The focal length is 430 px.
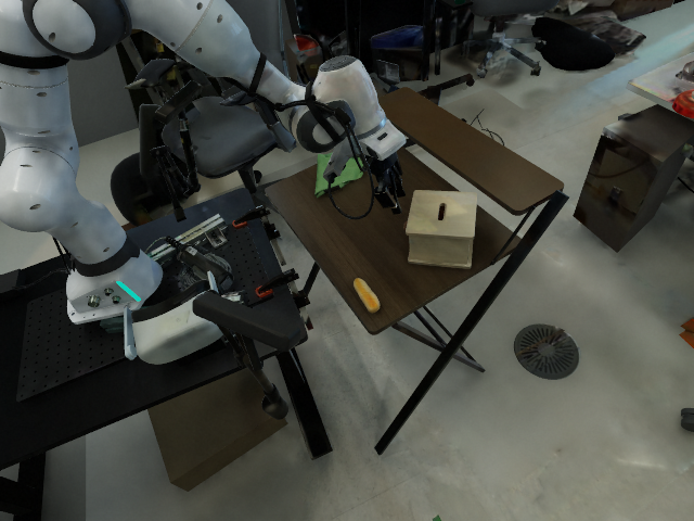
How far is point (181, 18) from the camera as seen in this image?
60.0 cm

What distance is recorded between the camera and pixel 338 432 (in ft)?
4.980

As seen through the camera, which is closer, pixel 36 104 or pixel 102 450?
pixel 36 104

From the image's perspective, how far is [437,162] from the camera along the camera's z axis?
2.382m

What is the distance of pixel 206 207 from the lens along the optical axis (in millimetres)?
1287

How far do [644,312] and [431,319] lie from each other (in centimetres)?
80.2

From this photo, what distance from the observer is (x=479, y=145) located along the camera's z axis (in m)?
1.107

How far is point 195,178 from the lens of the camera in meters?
1.273

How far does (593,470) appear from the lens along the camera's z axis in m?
1.321

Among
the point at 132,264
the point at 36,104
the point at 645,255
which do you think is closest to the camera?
the point at 36,104

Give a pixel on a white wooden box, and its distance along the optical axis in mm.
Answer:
(450, 241), 964 mm

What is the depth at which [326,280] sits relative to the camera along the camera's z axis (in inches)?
77.48

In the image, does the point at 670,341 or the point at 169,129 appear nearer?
the point at 670,341

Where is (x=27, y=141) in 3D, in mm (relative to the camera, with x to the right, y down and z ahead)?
(-555, -206, 740)

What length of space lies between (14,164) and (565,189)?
7.049 ft

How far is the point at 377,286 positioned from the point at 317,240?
23.1 centimetres

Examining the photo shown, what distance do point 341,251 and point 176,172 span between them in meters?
0.533

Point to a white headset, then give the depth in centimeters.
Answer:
(171, 334), 82.1 centimeters

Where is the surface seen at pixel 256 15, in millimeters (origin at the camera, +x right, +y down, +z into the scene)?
(-371, -1003, 1746)

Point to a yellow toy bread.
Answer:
(359,286)
